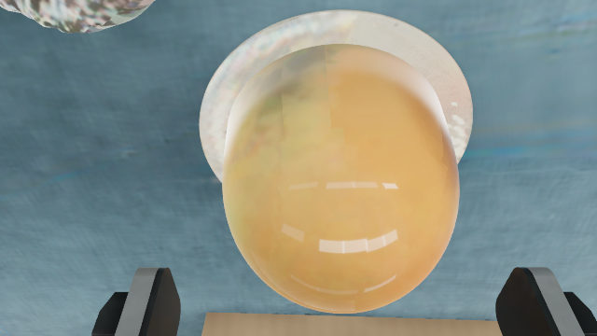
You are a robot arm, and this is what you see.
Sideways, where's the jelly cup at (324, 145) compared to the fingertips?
Left: 0.005 metres

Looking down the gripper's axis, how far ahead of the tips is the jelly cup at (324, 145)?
0.010 metres

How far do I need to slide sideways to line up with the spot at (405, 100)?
Right: 0.017 metres

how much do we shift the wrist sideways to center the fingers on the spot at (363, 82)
Right: 0.006 metres

